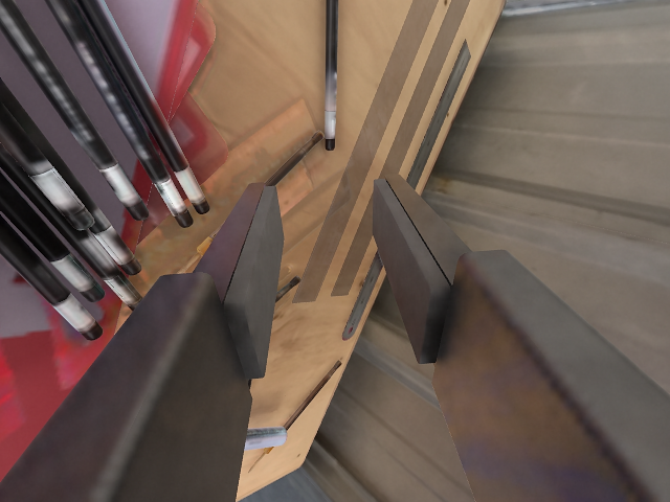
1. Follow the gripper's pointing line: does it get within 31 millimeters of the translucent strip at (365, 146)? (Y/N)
N
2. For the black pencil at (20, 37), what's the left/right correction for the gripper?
My estimate is 88 millimeters left.
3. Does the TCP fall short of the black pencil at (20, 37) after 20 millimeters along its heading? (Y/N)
Y
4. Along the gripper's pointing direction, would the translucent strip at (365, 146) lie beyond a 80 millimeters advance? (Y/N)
Y
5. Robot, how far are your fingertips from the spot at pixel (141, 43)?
About 104 millimeters straight-line.
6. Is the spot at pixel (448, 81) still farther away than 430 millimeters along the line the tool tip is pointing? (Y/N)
N
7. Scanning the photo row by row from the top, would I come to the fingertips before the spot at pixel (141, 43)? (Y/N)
N.
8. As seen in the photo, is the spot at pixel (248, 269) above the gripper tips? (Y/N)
N.
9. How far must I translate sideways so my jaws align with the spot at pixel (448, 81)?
I'd say 132 millimeters right.
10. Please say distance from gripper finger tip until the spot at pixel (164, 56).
Looks like 102 millimeters.
